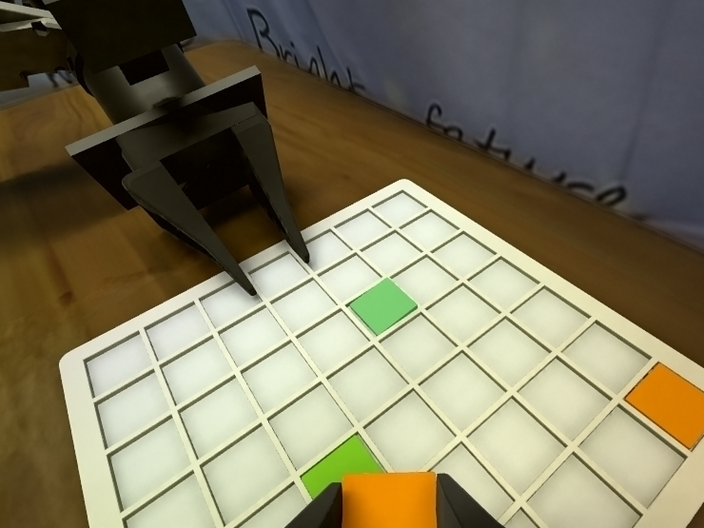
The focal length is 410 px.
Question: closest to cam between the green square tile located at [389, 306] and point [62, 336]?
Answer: The green square tile located at [389, 306], it seems.

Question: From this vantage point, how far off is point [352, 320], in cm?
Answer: Estimated at 20.7 cm.

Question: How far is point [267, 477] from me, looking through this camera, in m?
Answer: Its depth is about 0.164 m.

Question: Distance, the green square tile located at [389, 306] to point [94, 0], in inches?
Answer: Close to 6.5 in.

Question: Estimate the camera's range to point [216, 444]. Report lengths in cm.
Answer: It's 17.7 cm away.

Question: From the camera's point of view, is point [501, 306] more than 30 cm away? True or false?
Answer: False.

